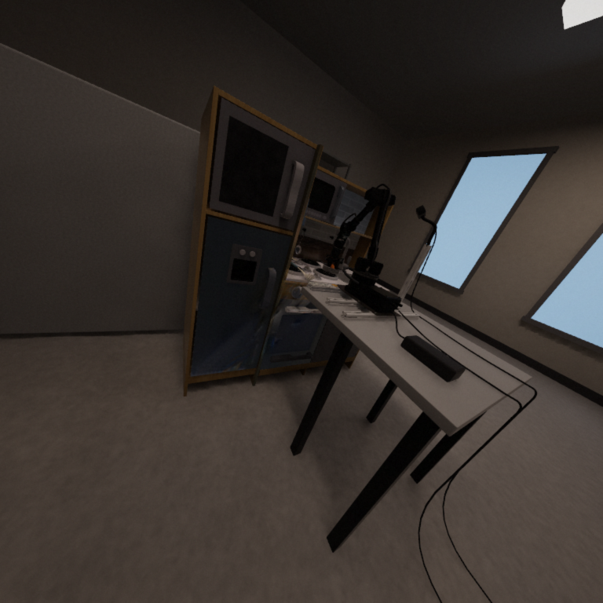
Let me know the depth of the freezer door at (250, 173). (Unit: mm) Just the number.
=> 599
How far back from the lens is the spot at (81, 147) in mm? Just the number.
=> 716
Given the oven door at (291, 347) and the spot at (101, 519), return the one farther from the camera.
=> oven door at (291, 347)
How far from the camera would you say the fridge door at (223, 328) is in mm? Just the number.
=> 808
Is the spot at (366, 374) nearer than 3300 mm to the camera or not?
=> yes
